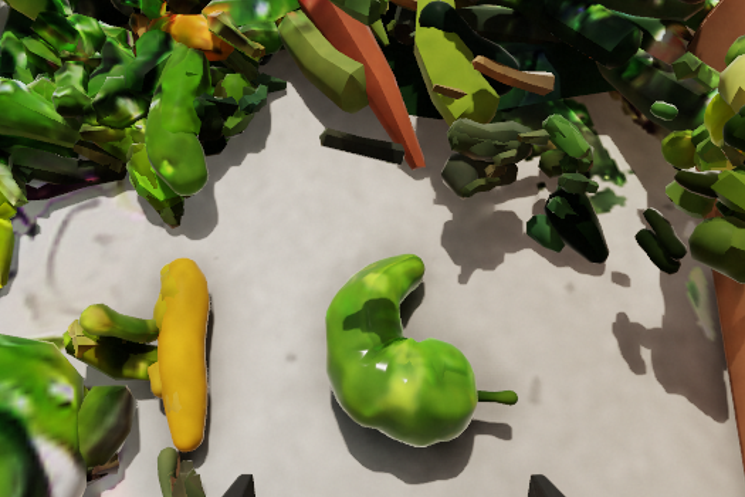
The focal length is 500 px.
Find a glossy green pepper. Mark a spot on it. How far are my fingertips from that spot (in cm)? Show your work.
Where the fingertips would meet: at (391, 491), depth ≈ 12.4 cm
Glossy green pepper: at (439, 402), depth ≈ 14.6 cm
Forward = object depth − fingertip depth = 14.6 − 12.4 = 2.2 cm
Right of the fingertips ≈ 1.5 cm
Down from the fingertips ≈ -1.4 cm
Total distance = √(forward² + right² + down²) = √(2.2² + 1.5² + (-1.4)²) = 3.0 cm
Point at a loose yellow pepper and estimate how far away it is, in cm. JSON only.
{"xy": [180, 306], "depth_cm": 17.5}
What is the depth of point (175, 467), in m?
0.163
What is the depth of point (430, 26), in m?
0.189
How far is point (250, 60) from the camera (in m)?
0.223
